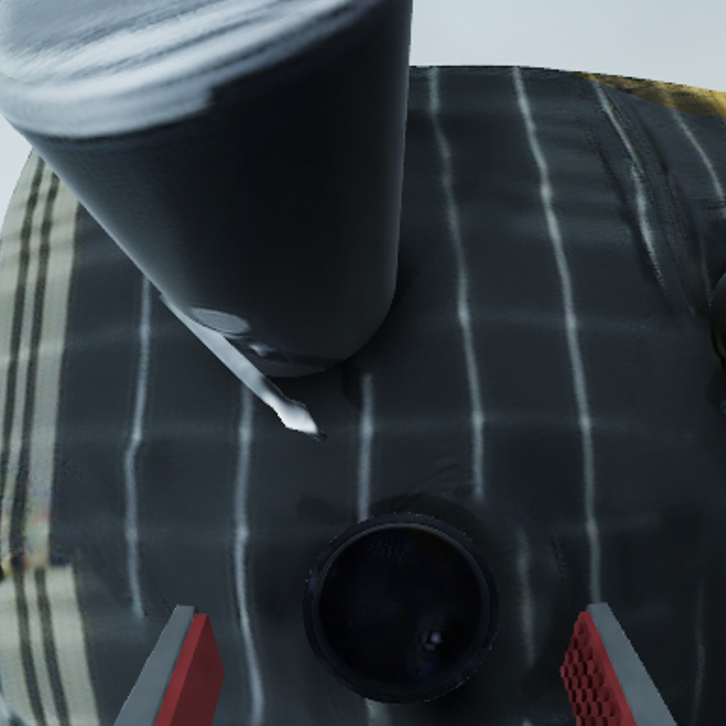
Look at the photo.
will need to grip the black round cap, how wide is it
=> 6.0cm
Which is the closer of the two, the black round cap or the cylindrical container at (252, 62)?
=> the cylindrical container
